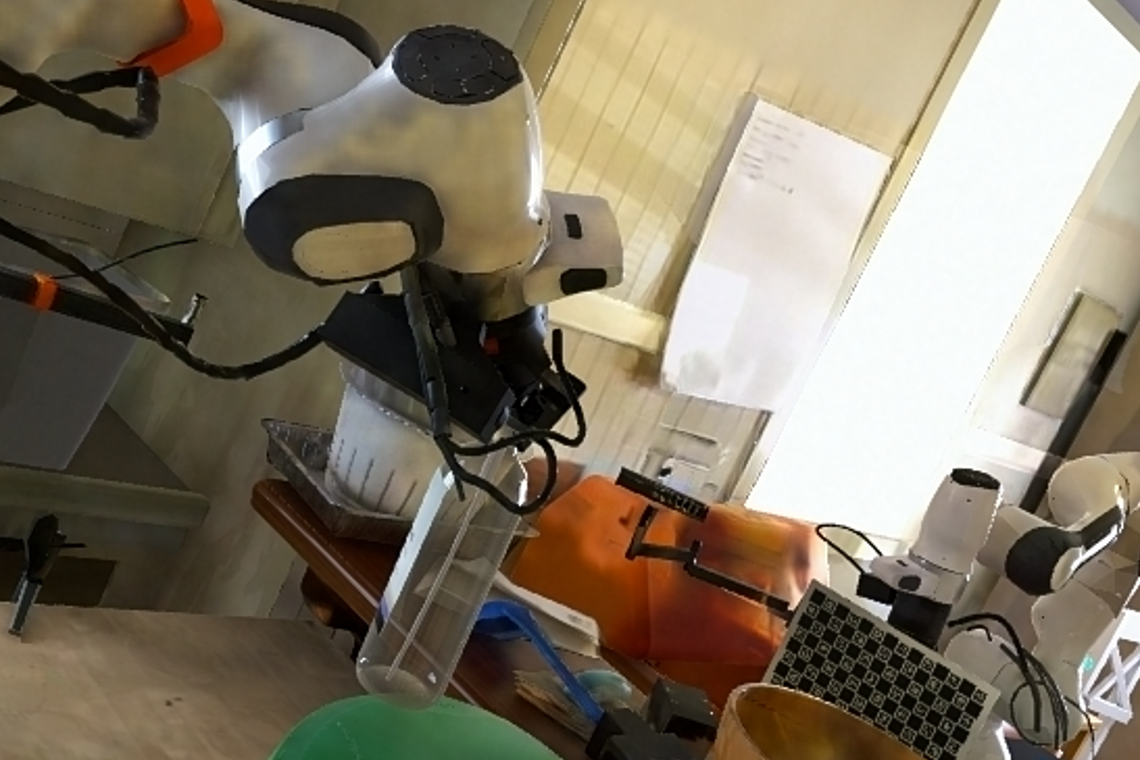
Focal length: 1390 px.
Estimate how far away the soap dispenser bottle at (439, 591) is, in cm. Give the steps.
Actual span ≈ 6.9 cm
Endpoints: (393, 572), (479, 609)
Span in pixels = √((479 - 393)² + (609 - 572)²) = 94 px
Distance = focal length × actual span / span in pixels = 1390 × 6.9 / 94 = 102.0 cm
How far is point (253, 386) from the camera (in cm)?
199.7
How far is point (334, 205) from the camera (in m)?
0.760
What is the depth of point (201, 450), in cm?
205.1
